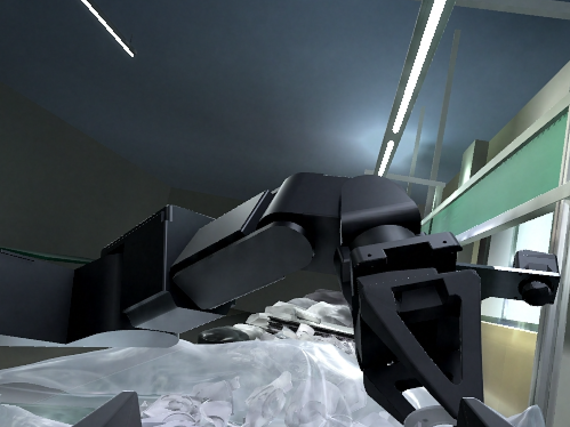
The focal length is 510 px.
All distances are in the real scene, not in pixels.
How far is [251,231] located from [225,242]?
0.024 meters

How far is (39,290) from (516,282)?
1.509 feet

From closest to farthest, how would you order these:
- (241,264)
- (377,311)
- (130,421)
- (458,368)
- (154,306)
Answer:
(130,421) → (377,311) → (458,368) → (241,264) → (154,306)

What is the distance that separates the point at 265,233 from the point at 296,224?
2.6cm

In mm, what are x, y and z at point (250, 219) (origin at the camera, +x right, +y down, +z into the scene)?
(-28, 5, 421)

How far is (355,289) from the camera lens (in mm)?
317

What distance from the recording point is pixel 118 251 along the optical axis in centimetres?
55.8

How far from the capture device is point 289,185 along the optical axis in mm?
416

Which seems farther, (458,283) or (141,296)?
(141,296)

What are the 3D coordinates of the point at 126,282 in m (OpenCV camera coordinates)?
(-0.158, 0.069, 0.512)

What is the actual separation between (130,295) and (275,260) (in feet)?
0.576

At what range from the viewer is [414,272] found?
0.953 feet

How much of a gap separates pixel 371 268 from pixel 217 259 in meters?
0.160

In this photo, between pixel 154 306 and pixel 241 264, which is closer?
pixel 241 264

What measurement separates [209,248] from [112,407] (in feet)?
1.118

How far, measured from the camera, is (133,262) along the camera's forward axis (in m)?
0.513

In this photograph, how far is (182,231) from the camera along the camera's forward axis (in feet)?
1.642

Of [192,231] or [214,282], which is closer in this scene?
[214,282]

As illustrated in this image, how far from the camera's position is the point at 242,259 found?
1.367 ft

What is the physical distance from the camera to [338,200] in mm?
387

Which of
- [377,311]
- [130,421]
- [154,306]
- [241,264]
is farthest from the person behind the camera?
[154,306]

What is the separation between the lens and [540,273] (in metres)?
0.323

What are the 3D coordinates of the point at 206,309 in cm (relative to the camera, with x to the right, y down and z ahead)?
(-7.5, 9.1, 48.5)
